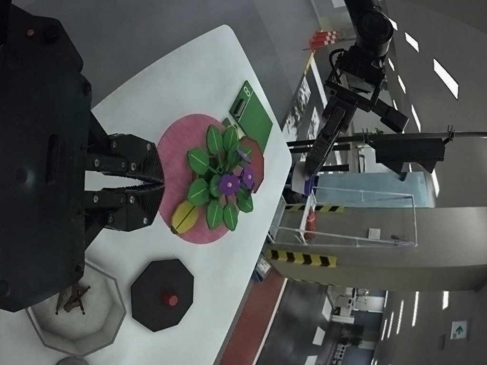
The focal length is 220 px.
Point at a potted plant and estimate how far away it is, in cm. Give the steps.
Position in the image: (206, 173)
Opposite edges: (221, 136), (221, 221)
Apparent size = 221 - 136 = 85 px
True size: about 11.5 cm
Depth = focal length * true size / apparent size = 220 * 11.5 / 85 = 29.8 cm
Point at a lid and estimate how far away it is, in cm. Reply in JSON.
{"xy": [163, 295], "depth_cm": 36.1}
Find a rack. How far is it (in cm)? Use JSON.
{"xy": [302, 228], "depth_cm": 203.5}
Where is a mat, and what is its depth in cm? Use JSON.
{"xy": [247, 118], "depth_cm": 62.3}
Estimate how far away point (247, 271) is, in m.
0.621
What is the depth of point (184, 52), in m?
0.429
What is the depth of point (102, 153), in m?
0.104
